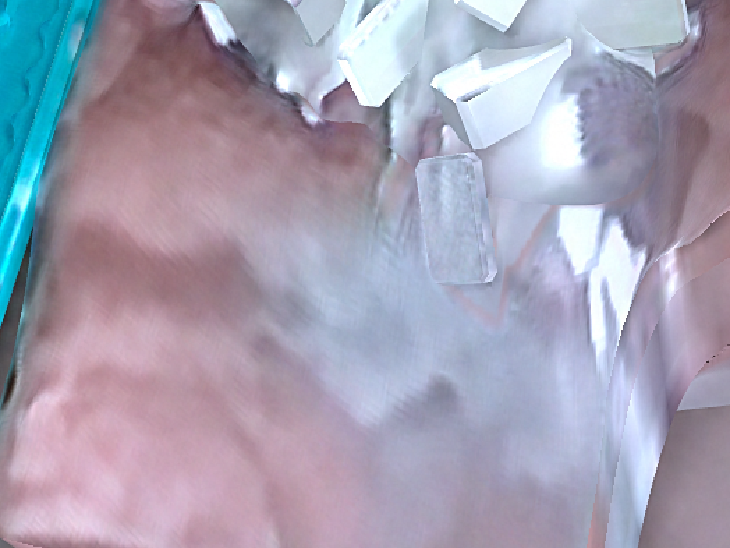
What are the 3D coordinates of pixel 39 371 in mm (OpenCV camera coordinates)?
(-66, 20, 493)

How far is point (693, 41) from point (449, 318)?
73 millimetres

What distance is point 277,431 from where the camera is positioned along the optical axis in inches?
19.40

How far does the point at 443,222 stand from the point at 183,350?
0.059 meters

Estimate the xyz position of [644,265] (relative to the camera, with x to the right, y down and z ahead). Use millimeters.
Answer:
(54, -2, 477)

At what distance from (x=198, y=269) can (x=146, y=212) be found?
0.053 feet

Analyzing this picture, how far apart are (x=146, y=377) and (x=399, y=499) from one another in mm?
57

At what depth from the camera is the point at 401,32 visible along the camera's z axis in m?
0.500

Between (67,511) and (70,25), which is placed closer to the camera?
(67,511)

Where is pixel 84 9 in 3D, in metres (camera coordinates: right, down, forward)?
(-0.060, -0.057, 0.521)

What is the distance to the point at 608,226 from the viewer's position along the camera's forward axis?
487 mm

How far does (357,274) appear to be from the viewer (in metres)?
0.500

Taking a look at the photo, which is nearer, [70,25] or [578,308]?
[578,308]

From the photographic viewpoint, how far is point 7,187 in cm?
51.0

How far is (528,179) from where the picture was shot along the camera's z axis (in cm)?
49.4

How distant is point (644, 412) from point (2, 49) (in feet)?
0.523

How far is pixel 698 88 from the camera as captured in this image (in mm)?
480

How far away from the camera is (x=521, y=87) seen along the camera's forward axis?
19.17 inches

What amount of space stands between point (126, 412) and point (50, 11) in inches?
3.74

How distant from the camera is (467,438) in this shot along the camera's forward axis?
0.488 metres
